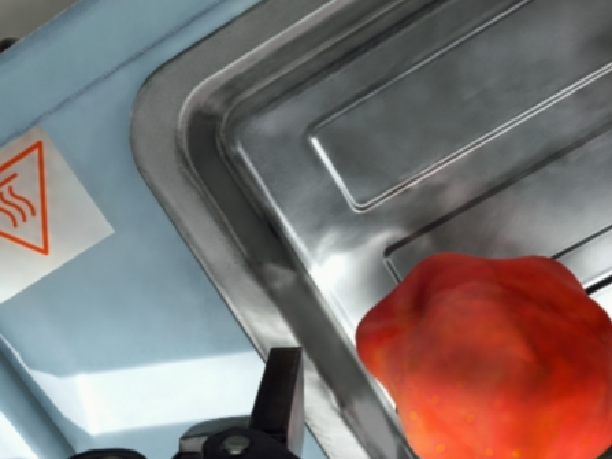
Input: Give the depth of the point at 373,228 relative to the camera. Use cm.
Output: 17.8
Input: how far away is the point at 282,287 from the camera in this shot
Use cm.
Output: 17.6
Input: Can you tell how far the point at 10,385 is from the camera? Use cm.
Output: 18.2
Input: Which one is less deep in the scene, the point at 185,32 or the point at 47,400?
Output: point at 185,32
